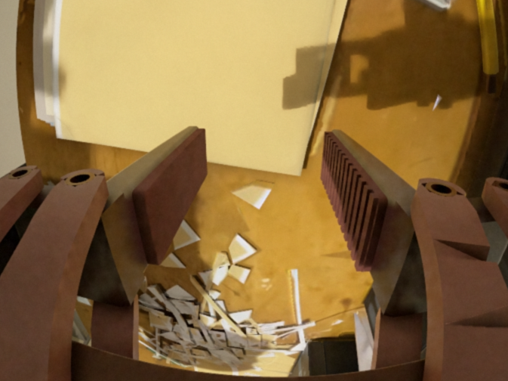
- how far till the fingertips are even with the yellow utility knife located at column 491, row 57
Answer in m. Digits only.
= 0.072
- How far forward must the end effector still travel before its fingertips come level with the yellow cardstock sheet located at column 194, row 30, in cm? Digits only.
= 7.9
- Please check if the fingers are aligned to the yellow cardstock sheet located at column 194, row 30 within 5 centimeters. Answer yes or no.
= no
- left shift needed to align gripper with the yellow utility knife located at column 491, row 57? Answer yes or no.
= no
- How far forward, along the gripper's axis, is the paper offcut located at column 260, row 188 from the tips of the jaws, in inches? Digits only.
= 3.6
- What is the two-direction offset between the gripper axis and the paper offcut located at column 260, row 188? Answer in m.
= left 0.005; down 0.059
